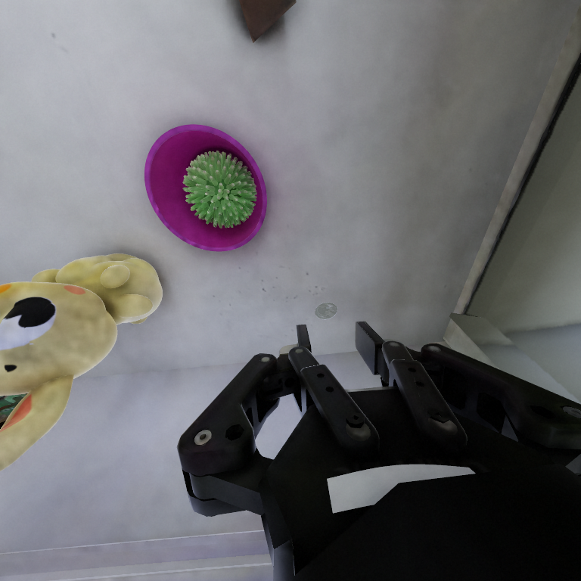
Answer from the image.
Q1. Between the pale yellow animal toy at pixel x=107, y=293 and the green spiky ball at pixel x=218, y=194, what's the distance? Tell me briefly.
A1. About 0.088 m, straight-line.

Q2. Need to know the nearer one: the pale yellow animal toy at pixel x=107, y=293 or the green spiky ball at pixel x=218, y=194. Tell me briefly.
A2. Looks like the green spiky ball.

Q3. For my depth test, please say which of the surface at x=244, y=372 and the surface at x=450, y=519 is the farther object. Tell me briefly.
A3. That would be the surface at x=244, y=372.

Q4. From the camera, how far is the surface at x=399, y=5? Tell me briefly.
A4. I'd estimate 0.099 m.

